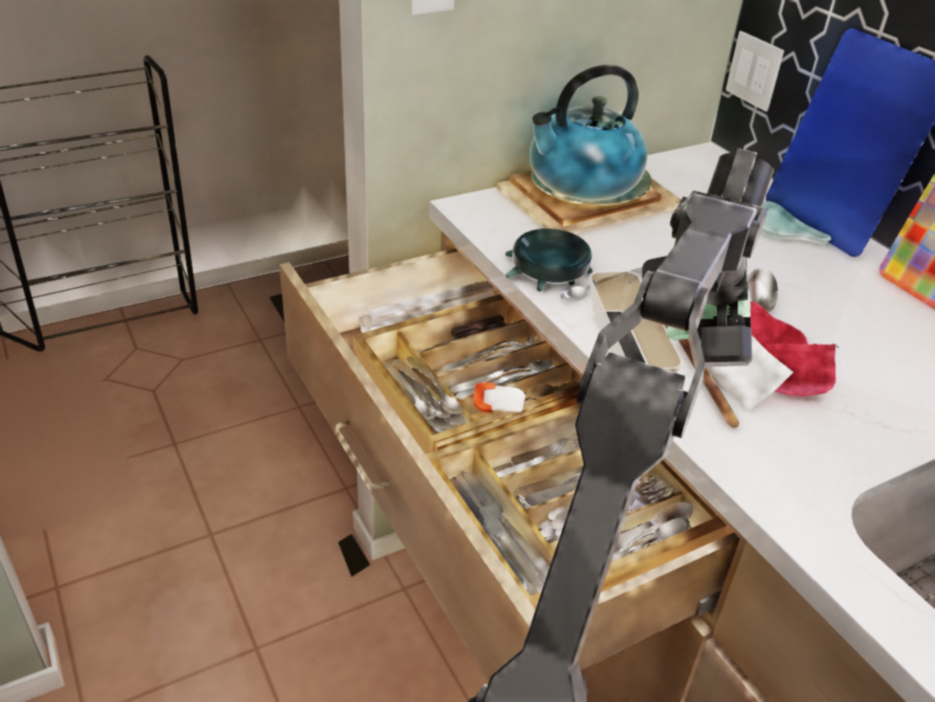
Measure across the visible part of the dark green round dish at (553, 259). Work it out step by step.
True size ≈ 12.2 cm
Endpoints: (513, 260), (591, 260)
Size in the image = 591 − 513 = 78 px
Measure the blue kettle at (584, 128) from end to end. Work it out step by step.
True size ≈ 20.8 cm
Endpoints: (577, 74), (594, 200)
Size in the image = √((594 − 577)² + (200 − 74)²) = 127 px
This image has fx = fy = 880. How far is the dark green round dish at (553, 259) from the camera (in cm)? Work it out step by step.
Depth = focal length × true size / size in the image = 880 × 12.2 / 78 = 137.6 cm
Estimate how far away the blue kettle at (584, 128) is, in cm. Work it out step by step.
Depth = focal length × true size / size in the image = 880 × 20.8 / 127 = 144.1 cm
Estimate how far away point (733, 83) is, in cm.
173.9
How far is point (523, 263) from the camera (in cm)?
137.2
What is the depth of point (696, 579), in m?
1.117
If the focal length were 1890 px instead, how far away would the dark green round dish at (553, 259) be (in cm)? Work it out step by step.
Depth = focal length × true size / size in the image = 1890 × 12.2 / 78 = 295.6 cm
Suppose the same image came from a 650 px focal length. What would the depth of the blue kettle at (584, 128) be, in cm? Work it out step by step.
Depth = focal length × true size / size in the image = 650 × 20.8 / 127 = 106.5 cm
